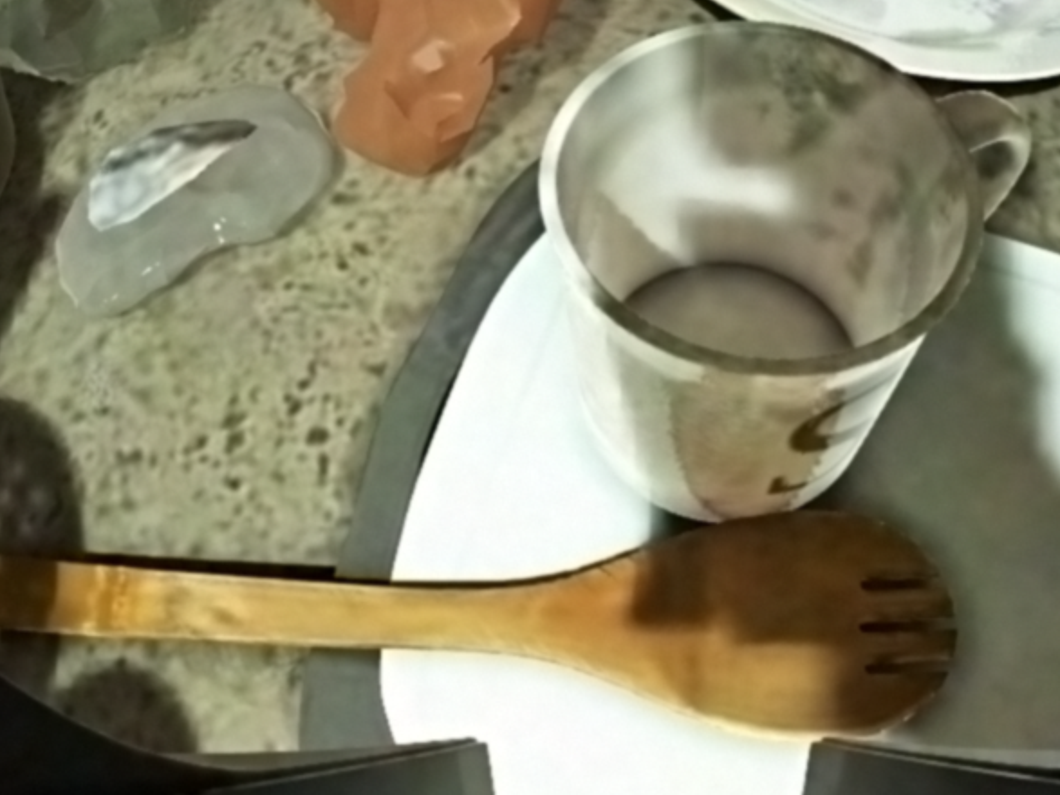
* **the white mug width estimate:** 8.4 cm
* **d(the wooden slotted spoon at (766, 635), the shiny white scrap at (147, 167)):** 26.2 cm
* **the white mug distance from viewpoint:** 27.5 cm
* **camera range to the wooden slotted spoon:** 24.4 cm
